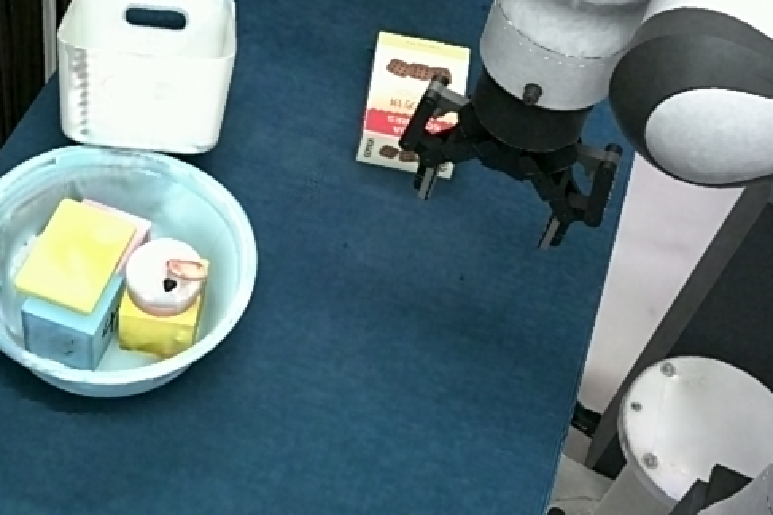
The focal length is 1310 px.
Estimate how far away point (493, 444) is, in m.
1.175
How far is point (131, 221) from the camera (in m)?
1.189
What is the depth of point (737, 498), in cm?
107.2
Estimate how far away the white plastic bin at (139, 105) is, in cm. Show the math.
Real size ≈ 15.5 cm
Edge pixels: (59, 59), (230, 75)
Size in the image = √((230 - 59)² + (75 - 59)²) = 172 px
Depth = focal length · real size / size in the image = 1310 · 15.5 / 172 = 118.1 cm
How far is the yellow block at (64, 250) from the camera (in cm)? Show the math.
Real size ≈ 7.6 cm
Edge pixels: (39, 237), (112, 276)
Size in the image = √((112 - 39)² + (276 - 237)²) = 83 px
Depth = focal length · real size / size in the image = 1310 · 7.6 / 83 = 120.0 cm
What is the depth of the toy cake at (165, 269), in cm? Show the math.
Real size ≈ 7.0 cm
Edge pixels: (147, 314), (178, 241)
Size in the image = √((178 - 147)² + (314 - 241)²) = 79 px
Depth = focal length · real size / size in the image = 1310 · 7.0 / 79 = 116.1 cm
